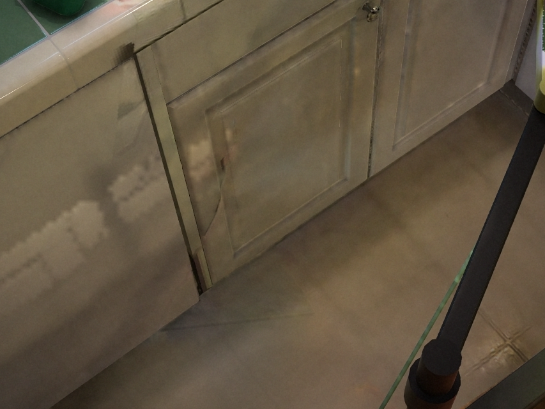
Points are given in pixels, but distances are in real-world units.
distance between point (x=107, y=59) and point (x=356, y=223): 3.2 ft
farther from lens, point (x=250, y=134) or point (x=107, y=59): point (x=250, y=134)
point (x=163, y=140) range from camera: 4.3 ft
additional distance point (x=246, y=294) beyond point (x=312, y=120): 1.1 ft
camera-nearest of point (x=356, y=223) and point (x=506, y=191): point (x=506, y=191)
